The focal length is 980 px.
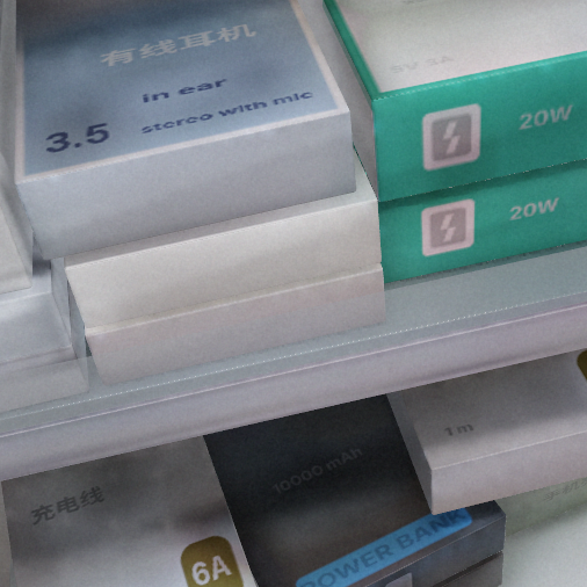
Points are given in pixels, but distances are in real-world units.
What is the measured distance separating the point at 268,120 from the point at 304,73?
21 millimetres

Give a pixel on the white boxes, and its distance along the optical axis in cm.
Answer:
(117,289), 24.0 cm

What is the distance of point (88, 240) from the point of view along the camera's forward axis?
23.4 cm

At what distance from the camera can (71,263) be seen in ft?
0.768

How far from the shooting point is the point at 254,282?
24.8cm

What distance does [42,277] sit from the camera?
237 mm

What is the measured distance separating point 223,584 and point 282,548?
0.038 meters

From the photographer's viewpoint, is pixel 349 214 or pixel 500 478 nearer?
pixel 349 214

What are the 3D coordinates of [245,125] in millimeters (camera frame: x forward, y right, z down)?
(226, -11, -39)

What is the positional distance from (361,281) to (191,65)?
2.75 inches

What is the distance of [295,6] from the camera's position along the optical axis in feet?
0.868

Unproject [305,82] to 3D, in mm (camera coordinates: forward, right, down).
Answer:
(236, 3, -51)

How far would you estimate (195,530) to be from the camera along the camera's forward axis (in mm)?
387

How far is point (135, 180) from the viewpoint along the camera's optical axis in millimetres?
226

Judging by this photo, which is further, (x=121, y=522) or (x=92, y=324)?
(x=121, y=522)

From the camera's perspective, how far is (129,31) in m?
0.265

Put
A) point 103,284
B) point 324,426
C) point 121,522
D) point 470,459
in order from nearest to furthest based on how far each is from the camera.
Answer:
point 103,284, point 470,459, point 121,522, point 324,426

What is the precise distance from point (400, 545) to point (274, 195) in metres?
0.207
